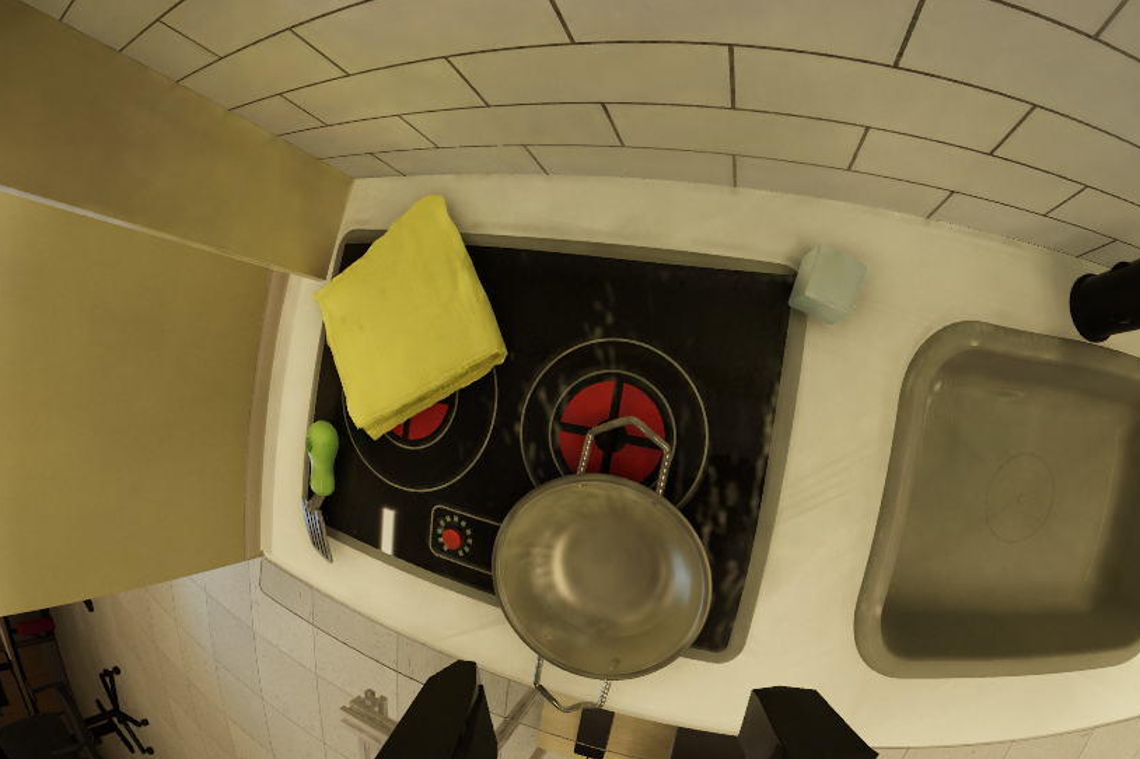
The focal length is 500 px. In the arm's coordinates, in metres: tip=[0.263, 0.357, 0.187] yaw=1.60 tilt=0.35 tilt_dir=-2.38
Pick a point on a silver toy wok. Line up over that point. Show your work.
Silver toy wok: pixel (616, 555)
Where the gripper would land: (682, 547)
Error right in the image ≈ -0.032 m
Error up in the image ≈ -0.008 m
Image right, in the arm's axes = (cos(yaw), sin(yaw)) = (cos(1.60), sin(1.60)) = (-0.029, 1.000)
Image up, in the arm's axes = (-sin(yaw), cos(yaw)) = (-1.000, -0.029)
Move = error right * image right + error up * image up = -0.032 * (-0.029, 1.000) + (-0.008) * (-1.000, -0.029) = (0.009, -0.032) m
Target = tip + move = (0.263, 0.357) + (0.009, -0.032) = (0.272, 0.325) m
Length of the move = sqrt(0.009^2 + (-0.032)^2) = 0.033 m
Already lined up (within 0.02 m)? 0.033 >= 0.02, so no
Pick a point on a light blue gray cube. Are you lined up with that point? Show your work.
Light blue gray cube: pixel (821, 284)
Where the gripper would land: (682, 547)
Error right in the image ≈ 0.058 m
Error up in the image ≈ 0.112 m
Image right, in the arm's axes = (cos(yaw), sin(yaw)) = (cos(1.60), sin(1.60)) = (-0.029, 1.000)
Image up, in the arm's axes = (-sin(yaw), cos(yaw)) = (-1.000, -0.029)
Move = error right * image right + error up * image up = 0.058 * (-0.029, 1.000) + 0.112 * (-1.000, -0.029) = (-0.114, 0.055) m
Target = tip + move = (0.263, 0.357) + (-0.114, 0.055) = (0.149, 0.412) m
Length of the move = sqrt((-0.114)^2 + 0.055^2) = 0.127 m
Lined up (within 0.02 m)? 0.127 >= 0.02, so no
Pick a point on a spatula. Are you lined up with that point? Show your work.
Spatula: pixel (318, 444)
Where the gripper would land: (682, 547)
Error right in the image ≈ -0.202 m
Error up in the image ≈ 0.037 m
Image right, in the arm's axes = (cos(yaw), sin(yaw)) = (cos(1.60), sin(1.60)) = (-0.029, 1.000)
Image up, in the arm's axes = (-sin(yaw), cos(yaw)) = (-1.000, -0.029)
Move = error right * image right + error up * image up = -0.202 * (-0.029, 1.000) + 0.037 * (-1.000, -0.029) = (-0.031, -0.203) m
Target = tip + move = (0.263, 0.357) + (-0.031, -0.203) = (0.232, 0.154) m
Length of the move = sqrt((-0.031)^2 + (-0.203)^2) = 0.205 m
Lined up (within 0.02 m)? 0.205 >= 0.02, so no
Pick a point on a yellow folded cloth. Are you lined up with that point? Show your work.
Yellow folded cloth: pixel (420, 340)
Where the gripper would land: (682, 547)
Error right in the image ≈ -0.137 m
Error up in the image ≈ 0.096 m
Image right, in the arm's axes = (cos(yaw), sin(yaw)) = (cos(1.60), sin(1.60)) = (-0.029, 1.000)
Image up, in the arm's axes = (-sin(yaw), cos(yaw)) = (-1.000, -0.029)
Move = error right * image right + error up * image up = -0.137 * (-0.029, 1.000) + 0.096 * (-1.000, -0.029) = (-0.092, -0.140) m
Target = tip + move = (0.263, 0.357) + (-0.092, -0.140) = (0.171, 0.217) m
Length of the move = sqrt((-0.092)^2 + (-0.140)^2) = 0.168 m
Lined up (within 0.02 m)? 0.168 >= 0.02, so no
